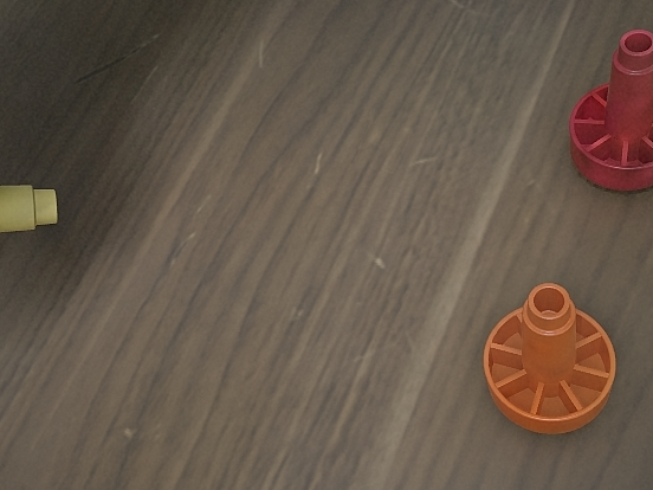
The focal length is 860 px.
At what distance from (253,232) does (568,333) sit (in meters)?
0.121

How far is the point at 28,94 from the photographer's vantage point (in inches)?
13.63

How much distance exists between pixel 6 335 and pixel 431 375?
0.144 meters

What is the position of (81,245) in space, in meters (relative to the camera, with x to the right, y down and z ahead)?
(-0.086, 0.000, 0.301)

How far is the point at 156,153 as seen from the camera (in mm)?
315

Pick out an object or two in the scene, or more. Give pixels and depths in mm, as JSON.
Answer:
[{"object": "red toy", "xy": [625, 143], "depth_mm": 256}, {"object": "orange toy", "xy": [561, 388], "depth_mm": 225}]

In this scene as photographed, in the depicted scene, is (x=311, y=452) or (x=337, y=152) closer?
(x=311, y=452)

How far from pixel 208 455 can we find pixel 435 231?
0.322 feet

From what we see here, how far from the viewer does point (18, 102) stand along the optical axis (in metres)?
0.345

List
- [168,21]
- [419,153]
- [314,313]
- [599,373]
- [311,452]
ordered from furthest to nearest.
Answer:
1. [168,21]
2. [419,153]
3. [314,313]
4. [311,452]
5. [599,373]

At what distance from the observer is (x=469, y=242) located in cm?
26.8

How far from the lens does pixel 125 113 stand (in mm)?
329

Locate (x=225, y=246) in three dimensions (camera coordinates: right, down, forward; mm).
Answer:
(-34, 1, 287)

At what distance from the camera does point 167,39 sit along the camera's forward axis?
1.131 ft

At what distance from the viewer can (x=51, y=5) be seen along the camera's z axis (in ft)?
1.220

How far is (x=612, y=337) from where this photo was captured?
24.3cm

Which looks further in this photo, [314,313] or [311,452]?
[314,313]

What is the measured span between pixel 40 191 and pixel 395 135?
0.398 ft
